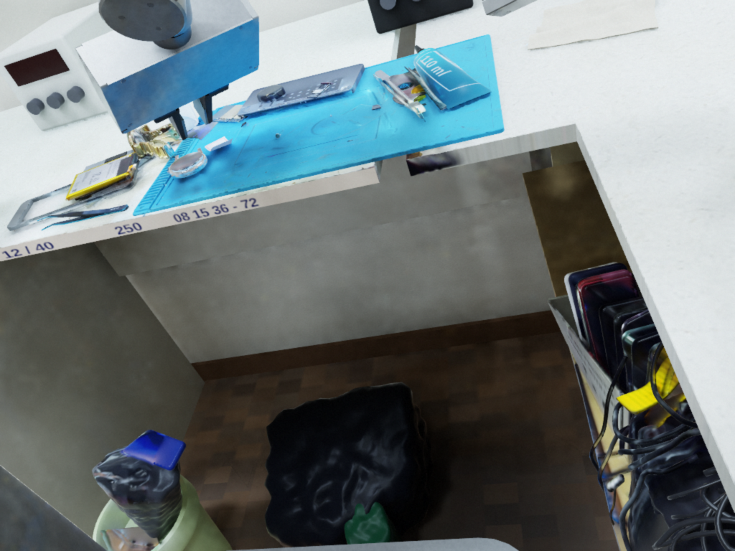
Of the black tweezers at pixel [91, 214] and the spot at [443, 410], which lies nearer to the camera? Answer in a sentence.
Answer:
Depth-wise, of the black tweezers at pixel [91, 214] and the spot at [443, 410], the nearer is the black tweezers at pixel [91, 214].
Now determine: the spot at [138, 530] or the beige cloth at pixel [581, 13], which is farther from the camera? Answer in a sentence.
Answer:
Measured from the camera, the farther of the spot at [138, 530] and the beige cloth at pixel [581, 13] is the spot at [138, 530].
Going by depth from the camera, is the spot at [18, 369] the nearer one relative to the grey phone chassis at pixel [342, 83]? Write 1 for yes and 0 for no.
Answer:
0
Pick the nearer of the spot at [667, 88] and the spot at [61, 17]. Answer in a sentence.
Answer:
Weighing the spot at [667, 88] against the spot at [61, 17] for camera distance, the nearer is the spot at [667, 88].
When you look at this picture and think about how far things are from the camera, which would you say is nearer, the spot at [119, 21] or the spot at [210, 49]? Answer in a sentence.
Answer:
Of the two, the spot at [119, 21] and the spot at [210, 49], the one nearest the camera is the spot at [119, 21].
What's the straight distance from the grey phone chassis at pixel [342, 83] over to the black tweezers at pixel [91, 214]? Answer in a sentence.
Answer:
The 3D distance between the grey phone chassis at pixel [342, 83] and the black tweezers at pixel [91, 214] comes to 330 mm.
distance from the beige cloth at pixel [581, 13] to the spot at [119, 21]? Answer in a sentence.
Answer:
The straight-line distance between the beige cloth at pixel [581, 13] and the spot at [119, 21] is 527 mm.
